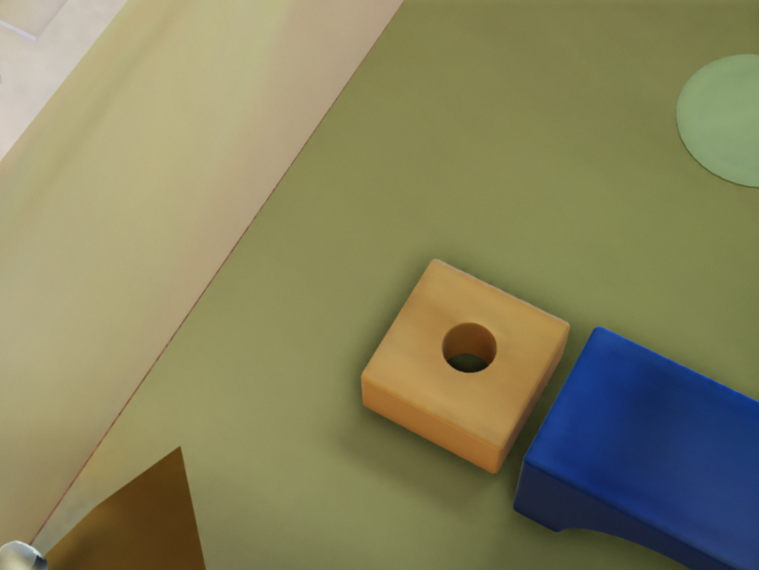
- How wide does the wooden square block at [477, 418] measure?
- The wooden square block at [477, 418] has a width of 31 mm.
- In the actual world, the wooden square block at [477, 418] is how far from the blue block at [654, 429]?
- distance from the wooden square block at [477, 418] to the blue block at [654, 429] is roughly 33 mm
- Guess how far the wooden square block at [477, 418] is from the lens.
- The camera sees the wooden square block at [477, 418] at a depth of 247 mm.
